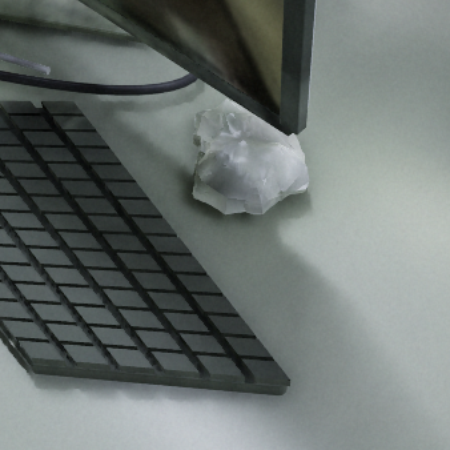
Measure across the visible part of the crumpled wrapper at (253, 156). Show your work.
Real size ≈ 7.5 cm
Endpoints: (197, 156), (304, 156)
Apparent size = 304 - 197 = 107 px
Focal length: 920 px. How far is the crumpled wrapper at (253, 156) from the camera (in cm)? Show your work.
Depth = focal length · real size / apparent size = 920 · 7.5 / 107 = 64.5 cm
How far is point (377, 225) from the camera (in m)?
0.64
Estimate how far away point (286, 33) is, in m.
0.48
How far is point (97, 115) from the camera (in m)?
0.70
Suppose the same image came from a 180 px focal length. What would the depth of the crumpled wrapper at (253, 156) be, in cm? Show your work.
Depth = focal length · real size / apparent size = 180 · 7.5 / 107 = 12.6 cm
